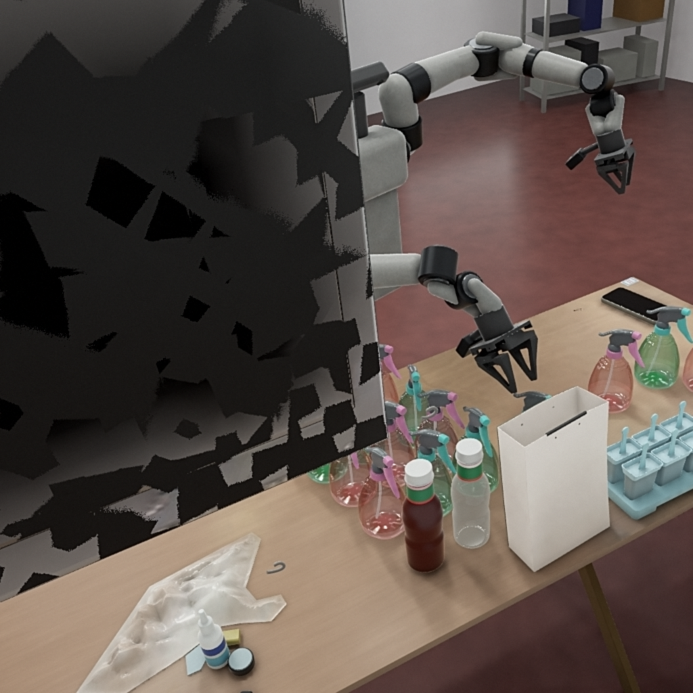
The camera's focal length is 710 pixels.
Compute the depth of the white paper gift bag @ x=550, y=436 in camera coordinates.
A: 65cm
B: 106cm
B
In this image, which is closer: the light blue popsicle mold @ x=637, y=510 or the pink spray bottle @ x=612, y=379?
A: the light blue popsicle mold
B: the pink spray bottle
A
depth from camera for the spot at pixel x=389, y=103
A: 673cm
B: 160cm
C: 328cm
B
